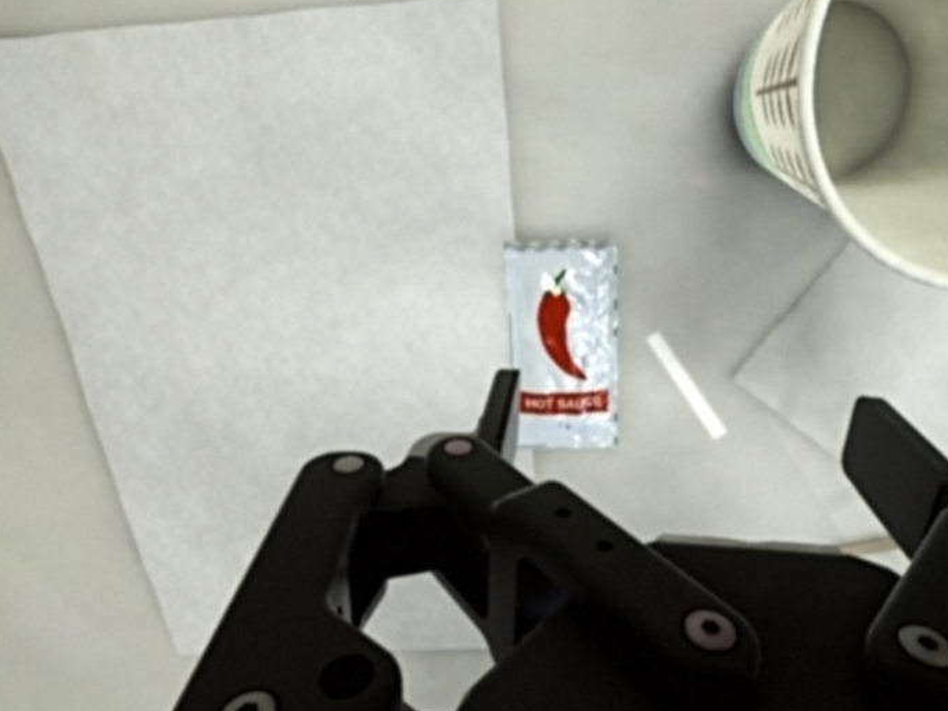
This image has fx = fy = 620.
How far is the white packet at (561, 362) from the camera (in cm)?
26.5
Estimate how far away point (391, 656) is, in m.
0.07
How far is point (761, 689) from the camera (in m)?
0.07
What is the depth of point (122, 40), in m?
0.22
